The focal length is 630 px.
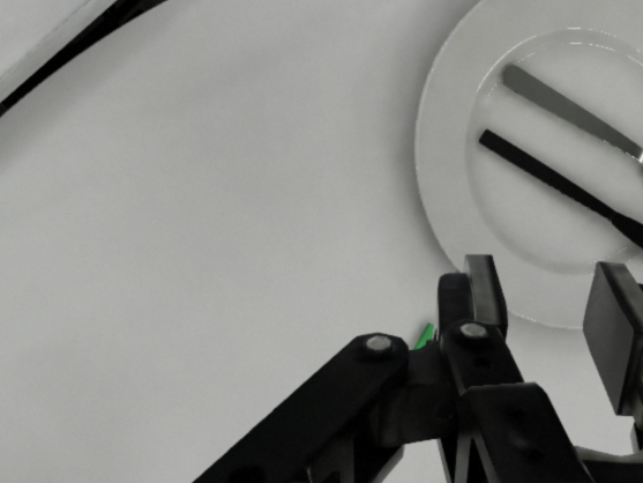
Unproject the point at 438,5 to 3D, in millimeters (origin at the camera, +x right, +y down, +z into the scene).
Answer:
(85, -167, 466)

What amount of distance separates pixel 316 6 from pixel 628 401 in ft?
1.29

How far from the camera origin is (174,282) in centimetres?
45.3

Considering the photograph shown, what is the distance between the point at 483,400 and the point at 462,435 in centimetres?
1.1

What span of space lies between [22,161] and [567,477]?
0.44 m

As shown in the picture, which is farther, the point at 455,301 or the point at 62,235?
the point at 62,235

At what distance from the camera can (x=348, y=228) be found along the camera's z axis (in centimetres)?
46.1

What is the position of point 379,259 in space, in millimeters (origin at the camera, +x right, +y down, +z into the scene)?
(43, 14, 462)

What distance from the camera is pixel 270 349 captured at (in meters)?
0.46

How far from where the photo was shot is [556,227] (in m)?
0.46

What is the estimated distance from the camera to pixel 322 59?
46.1 centimetres

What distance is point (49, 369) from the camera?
1.467 feet

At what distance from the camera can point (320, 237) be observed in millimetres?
459

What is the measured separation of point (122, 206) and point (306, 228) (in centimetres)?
12.1

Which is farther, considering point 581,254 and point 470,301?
point 581,254

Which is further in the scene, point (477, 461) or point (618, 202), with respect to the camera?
point (618, 202)

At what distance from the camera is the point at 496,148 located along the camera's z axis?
0.45 metres
